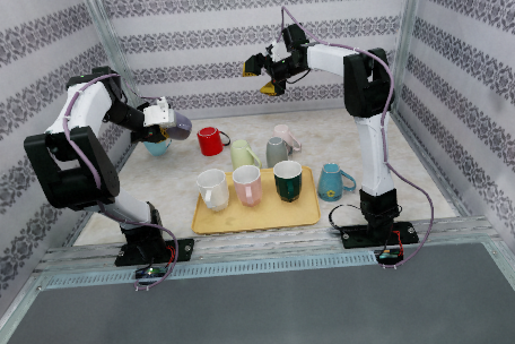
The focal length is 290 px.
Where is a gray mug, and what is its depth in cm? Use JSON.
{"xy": [278, 152], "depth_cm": 99.9}
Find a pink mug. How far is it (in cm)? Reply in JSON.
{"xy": [246, 174], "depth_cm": 90.4}
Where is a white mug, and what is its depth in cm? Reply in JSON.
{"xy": [217, 189], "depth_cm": 83.2}
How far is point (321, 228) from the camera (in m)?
0.831
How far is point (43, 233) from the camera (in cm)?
81.8
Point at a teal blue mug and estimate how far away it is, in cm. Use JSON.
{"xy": [333, 181], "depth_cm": 86.3}
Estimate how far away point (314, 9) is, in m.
1.153
